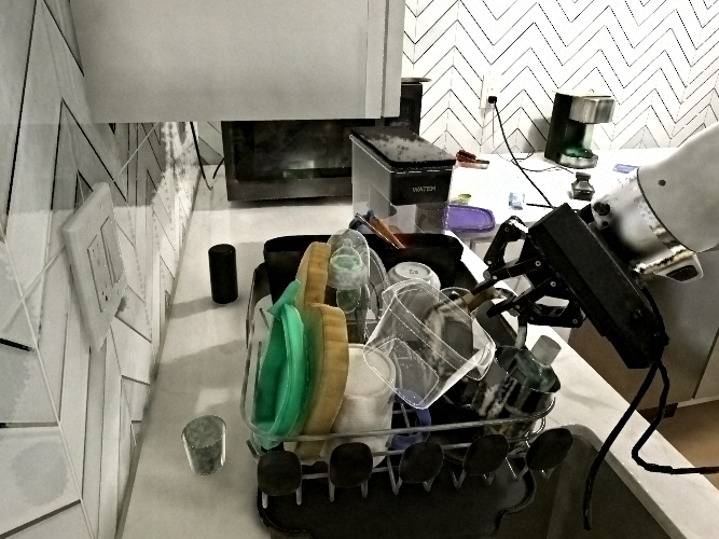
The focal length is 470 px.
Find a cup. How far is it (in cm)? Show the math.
Pixel: (209, 460)
Opposite edges: (184, 445), (225, 445)
Apparent span = 225 - 184 = 41 px
True span ≈ 4.3 cm
Depth = focal length · true span / apparent span = 470 · 4.3 / 41 = 49.3 cm
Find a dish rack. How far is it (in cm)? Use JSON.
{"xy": [274, 475], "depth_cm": 39.4}
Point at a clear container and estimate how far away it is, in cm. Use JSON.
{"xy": [408, 346], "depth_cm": 41.0}
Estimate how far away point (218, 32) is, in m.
0.47
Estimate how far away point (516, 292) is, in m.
1.36
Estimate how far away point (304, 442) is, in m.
0.43
